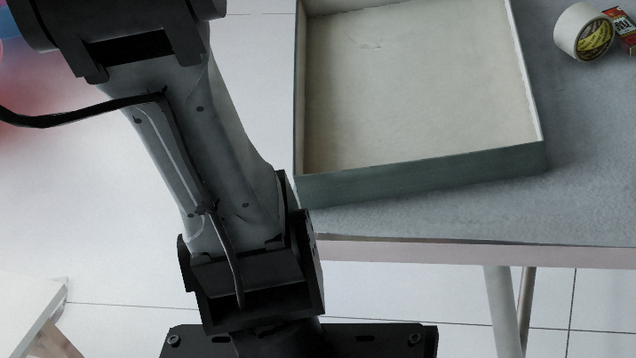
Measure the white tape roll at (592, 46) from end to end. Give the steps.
Real span ≈ 5.7 cm
Edges: (560, 16), (608, 48)
Apparent span = √((608 - 560)² + (48 - 16)²) = 58 px
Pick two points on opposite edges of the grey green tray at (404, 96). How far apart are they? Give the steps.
Real span ≈ 22.4 cm
Edges: (293, 100), (525, 63)
Apparent span = √((525 - 293)² + (100 - 63)²) = 235 px
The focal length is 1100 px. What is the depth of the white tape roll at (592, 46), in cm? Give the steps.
Distance from the camera = focal length × real span / apparent span = 1100 × 5.7 / 58 = 108.1 cm
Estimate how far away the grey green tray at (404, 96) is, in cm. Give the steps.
Distance from the camera = focal length × real span / apparent span = 1100 × 22.4 / 235 = 104.9 cm
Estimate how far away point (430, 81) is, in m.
1.049
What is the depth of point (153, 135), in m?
0.596
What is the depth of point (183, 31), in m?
0.526
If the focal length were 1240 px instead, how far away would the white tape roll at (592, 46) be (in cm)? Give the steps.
Distance from the camera = focal length × real span / apparent span = 1240 × 5.7 / 58 = 121.9 cm
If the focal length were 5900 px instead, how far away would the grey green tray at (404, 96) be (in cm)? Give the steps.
Distance from the camera = focal length × real span / apparent span = 5900 × 22.4 / 235 = 562.4 cm
